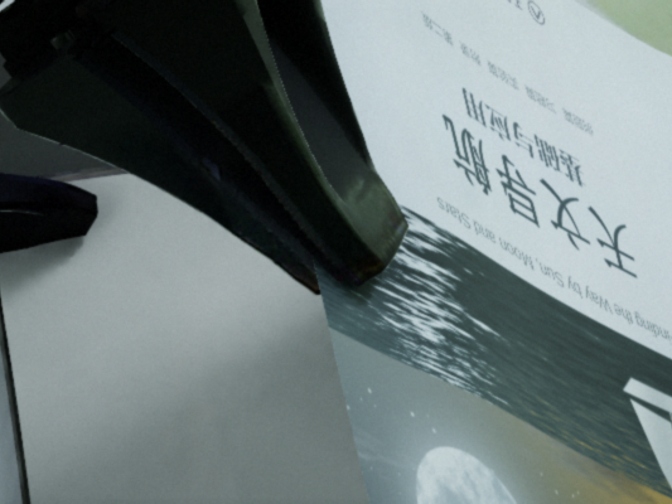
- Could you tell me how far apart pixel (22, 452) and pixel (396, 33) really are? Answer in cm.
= 16
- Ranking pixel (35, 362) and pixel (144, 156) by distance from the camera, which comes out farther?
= pixel (35, 362)
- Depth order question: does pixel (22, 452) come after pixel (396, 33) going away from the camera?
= Yep.
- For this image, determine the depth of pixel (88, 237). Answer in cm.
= 64
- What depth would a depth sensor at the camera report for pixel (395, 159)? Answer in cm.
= 51
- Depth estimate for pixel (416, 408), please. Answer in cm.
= 47
